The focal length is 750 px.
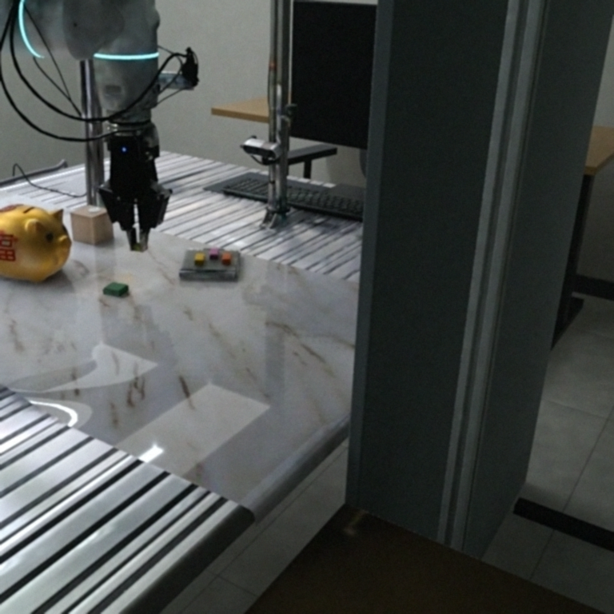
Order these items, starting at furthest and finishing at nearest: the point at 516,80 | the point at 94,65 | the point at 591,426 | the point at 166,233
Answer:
1. the point at 591,426
2. the point at 166,233
3. the point at 94,65
4. the point at 516,80

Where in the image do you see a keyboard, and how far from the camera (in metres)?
[356, 213], 1.675 metres

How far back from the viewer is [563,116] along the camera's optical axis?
1.400 metres

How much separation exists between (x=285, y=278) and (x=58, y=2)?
1.913 ft

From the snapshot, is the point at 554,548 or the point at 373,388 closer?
the point at 373,388

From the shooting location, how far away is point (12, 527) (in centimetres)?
75.7

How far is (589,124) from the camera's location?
162.7cm

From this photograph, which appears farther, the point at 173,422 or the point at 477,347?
the point at 173,422

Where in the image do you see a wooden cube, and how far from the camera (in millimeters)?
[93,233], 1475 millimeters

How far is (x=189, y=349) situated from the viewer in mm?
1108

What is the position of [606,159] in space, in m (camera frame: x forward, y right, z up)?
(2.413, 0.958, 0.472)

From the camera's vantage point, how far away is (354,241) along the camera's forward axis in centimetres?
157.2

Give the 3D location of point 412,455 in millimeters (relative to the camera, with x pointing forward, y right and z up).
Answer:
(1108, 156, -218)

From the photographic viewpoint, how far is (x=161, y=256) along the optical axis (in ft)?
4.756

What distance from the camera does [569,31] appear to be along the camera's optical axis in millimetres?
1289

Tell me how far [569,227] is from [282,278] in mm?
743

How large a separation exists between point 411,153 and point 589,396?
6.254 ft

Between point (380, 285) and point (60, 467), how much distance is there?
1.358ft

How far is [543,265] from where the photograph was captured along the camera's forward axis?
61.88 inches

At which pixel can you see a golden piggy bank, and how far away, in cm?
(27, 256), 127.4 cm
